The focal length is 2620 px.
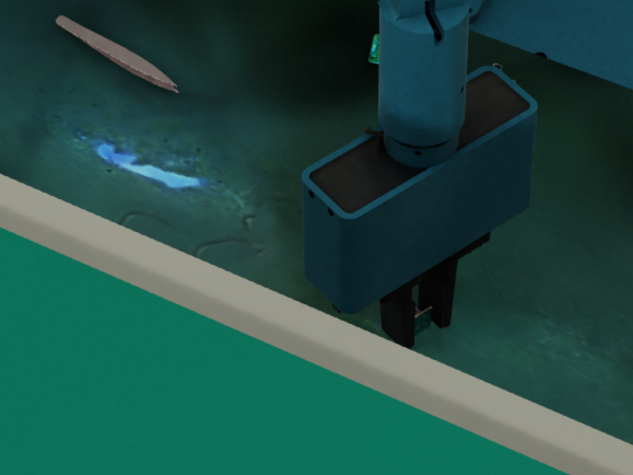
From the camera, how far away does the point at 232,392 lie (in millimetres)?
1103

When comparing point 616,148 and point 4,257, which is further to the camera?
point 616,148

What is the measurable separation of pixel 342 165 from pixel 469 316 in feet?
0.741

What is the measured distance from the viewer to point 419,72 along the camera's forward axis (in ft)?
4.582

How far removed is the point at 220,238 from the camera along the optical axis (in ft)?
5.532

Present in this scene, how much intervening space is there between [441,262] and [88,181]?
277mm

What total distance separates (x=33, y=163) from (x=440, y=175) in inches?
14.32

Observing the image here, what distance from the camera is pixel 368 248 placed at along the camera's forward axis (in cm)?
146.1

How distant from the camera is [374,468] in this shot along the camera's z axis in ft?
3.552

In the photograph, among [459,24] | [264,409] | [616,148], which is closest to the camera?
[264,409]

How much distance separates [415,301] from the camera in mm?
1657

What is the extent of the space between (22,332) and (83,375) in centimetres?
3.5

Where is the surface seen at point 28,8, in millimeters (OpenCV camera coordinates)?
(-195, -155, 1777)

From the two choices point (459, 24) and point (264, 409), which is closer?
point (264, 409)

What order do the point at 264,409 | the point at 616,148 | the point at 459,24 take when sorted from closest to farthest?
the point at 264,409 → the point at 459,24 → the point at 616,148

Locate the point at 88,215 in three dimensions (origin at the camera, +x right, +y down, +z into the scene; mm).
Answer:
(-102, -10, 1166)

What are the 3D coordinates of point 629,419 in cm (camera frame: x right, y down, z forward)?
(19.3, 11.2, 161.0)

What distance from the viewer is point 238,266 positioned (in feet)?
5.499

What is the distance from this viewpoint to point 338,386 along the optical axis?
110.1cm

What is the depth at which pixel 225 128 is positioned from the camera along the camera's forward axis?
1.724 m

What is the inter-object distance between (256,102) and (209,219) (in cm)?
9.1

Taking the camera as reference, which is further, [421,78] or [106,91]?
[106,91]

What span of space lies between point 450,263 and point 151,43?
1.038 ft
